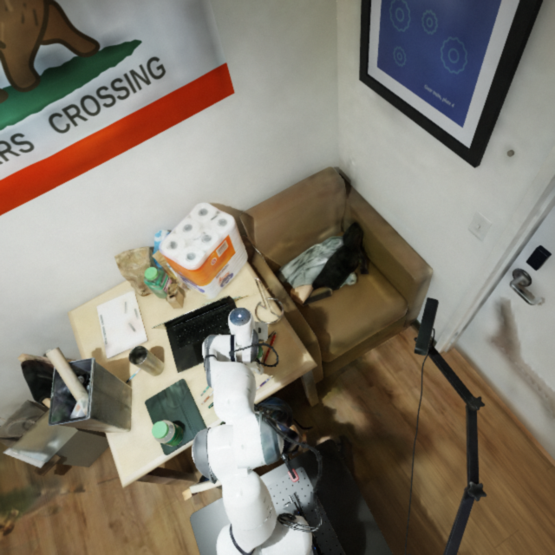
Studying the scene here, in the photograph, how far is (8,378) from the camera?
2140 millimetres

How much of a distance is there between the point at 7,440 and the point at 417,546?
218.4 centimetres

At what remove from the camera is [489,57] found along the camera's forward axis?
1055 millimetres

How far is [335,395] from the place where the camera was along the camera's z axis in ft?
7.739

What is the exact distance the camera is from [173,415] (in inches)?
65.05

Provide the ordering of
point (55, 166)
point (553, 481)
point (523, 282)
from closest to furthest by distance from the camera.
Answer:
point (55, 166) → point (523, 282) → point (553, 481)

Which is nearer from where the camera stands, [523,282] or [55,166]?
[55,166]

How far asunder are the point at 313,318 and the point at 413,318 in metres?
0.660

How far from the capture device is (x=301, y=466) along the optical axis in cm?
149.2

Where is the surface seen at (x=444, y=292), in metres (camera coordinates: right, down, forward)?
(0.820, 0.075, 1.947)

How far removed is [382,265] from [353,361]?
655 millimetres

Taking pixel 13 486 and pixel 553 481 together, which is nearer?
pixel 553 481

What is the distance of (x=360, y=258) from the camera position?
2.215 m

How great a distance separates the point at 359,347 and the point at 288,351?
0.672 metres

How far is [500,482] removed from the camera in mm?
2029

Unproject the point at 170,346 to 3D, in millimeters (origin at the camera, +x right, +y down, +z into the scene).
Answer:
(-493, 317, 1825)

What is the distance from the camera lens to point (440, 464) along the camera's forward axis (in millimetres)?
2106
